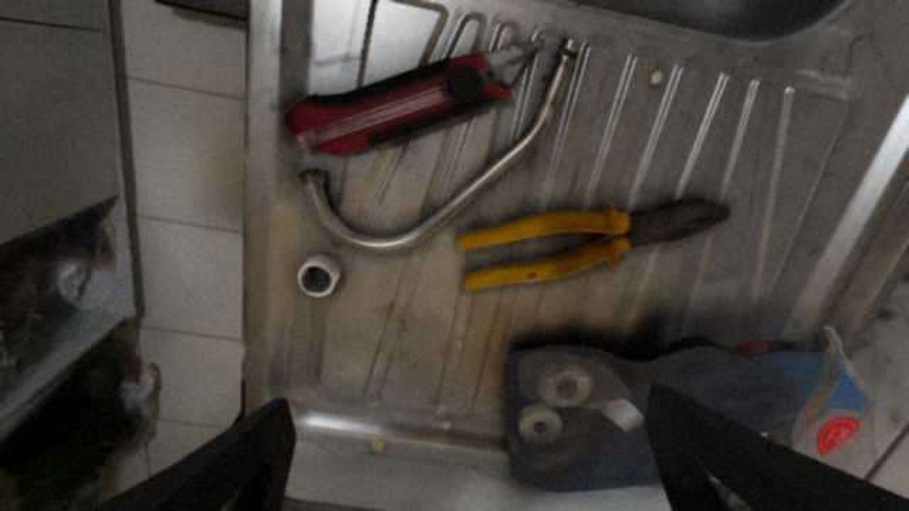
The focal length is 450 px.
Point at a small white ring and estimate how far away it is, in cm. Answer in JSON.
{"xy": [321, 287], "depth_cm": 37.1}
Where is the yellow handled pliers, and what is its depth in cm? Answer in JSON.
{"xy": [676, 219], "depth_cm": 35.0}
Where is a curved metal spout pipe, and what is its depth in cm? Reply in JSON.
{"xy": [563, 58], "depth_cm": 30.3}
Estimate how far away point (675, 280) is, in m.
0.383
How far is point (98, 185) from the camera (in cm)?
104.6
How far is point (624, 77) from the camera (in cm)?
32.4
